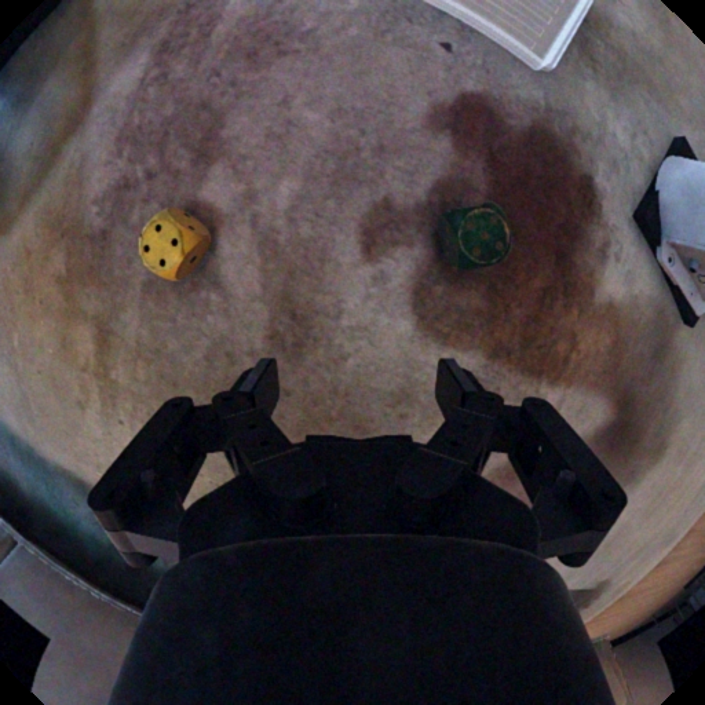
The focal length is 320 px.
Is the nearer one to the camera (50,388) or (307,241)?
(307,241)

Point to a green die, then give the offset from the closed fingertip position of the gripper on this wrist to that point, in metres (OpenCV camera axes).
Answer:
[481,226], offset (0.096, -0.107, 0.063)

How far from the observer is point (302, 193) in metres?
0.257

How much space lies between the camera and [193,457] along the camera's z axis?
0.104 m

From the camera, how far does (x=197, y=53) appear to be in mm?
196

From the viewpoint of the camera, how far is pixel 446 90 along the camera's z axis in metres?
0.218

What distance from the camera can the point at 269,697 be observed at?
0.044ft

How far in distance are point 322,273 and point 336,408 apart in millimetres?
138

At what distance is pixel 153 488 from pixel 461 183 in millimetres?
302

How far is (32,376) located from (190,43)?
50.7 centimetres

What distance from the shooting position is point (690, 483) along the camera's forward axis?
42.8 centimetres

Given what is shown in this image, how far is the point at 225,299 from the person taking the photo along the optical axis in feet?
0.953

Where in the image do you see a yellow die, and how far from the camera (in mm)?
[170, 232], 220 mm

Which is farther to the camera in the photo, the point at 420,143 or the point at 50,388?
the point at 50,388

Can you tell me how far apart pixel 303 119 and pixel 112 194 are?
0.216m

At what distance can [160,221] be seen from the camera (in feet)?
0.710

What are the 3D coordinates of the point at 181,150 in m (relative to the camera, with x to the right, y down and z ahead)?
(-0.164, -0.194, 0.237)

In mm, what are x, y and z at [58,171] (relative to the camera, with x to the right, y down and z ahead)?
(-355, -219, 228)
